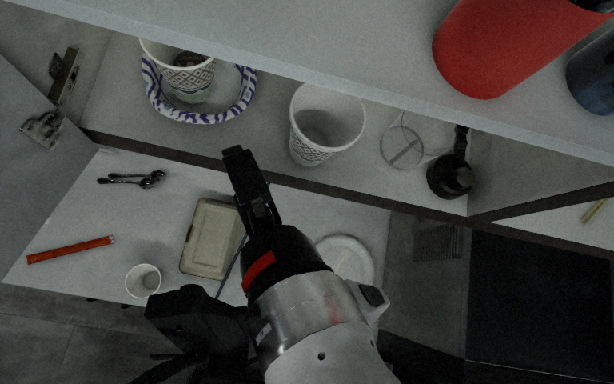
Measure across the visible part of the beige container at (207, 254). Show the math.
Actual size ~ 23.3 cm
Edges: (202, 278), (221, 200)
Apparent size = sqrt((221 - 202)**2 + (278 - 200)**2) = 80 px
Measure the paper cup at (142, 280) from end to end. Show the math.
Actual size ~ 9.4 cm
Edges: (131, 268), (154, 292)
Apparent size = sqrt((154 - 131)**2 + (292 - 268)**2) = 33 px
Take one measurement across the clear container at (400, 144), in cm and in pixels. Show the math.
Actual size ~ 9.9 cm
Edges: (382, 134), (447, 152)
Apparent size = sqrt((447 - 382)**2 + (152 - 134)**2) = 67 px
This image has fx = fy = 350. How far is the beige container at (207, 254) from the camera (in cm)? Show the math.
Depth = focal length * actual size / apparent size = 350 * 23.3 / 80 = 101.9 cm
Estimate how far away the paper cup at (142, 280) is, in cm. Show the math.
Depth = focal length * actual size / apparent size = 350 * 9.4 / 33 = 99.7 cm
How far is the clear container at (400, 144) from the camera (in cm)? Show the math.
Depth = focal length * actual size / apparent size = 350 * 9.9 / 67 = 51.7 cm
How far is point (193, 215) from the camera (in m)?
1.06
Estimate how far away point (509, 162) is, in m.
0.48
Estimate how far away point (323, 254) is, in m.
1.16
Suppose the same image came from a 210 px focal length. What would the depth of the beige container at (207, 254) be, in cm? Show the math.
Depth = focal length * actual size / apparent size = 210 * 23.3 / 80 = 61.2 cm
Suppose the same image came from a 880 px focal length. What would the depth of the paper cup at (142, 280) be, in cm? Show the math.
Depth = focal length * actual size / apparent size = 880 * 9.4 / 33 = 250.7 cm
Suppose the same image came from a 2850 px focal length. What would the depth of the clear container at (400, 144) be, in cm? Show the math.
Depth = focal length * actual size / apparent size = 2850 * 9.9 / 67 = 421.1 cm
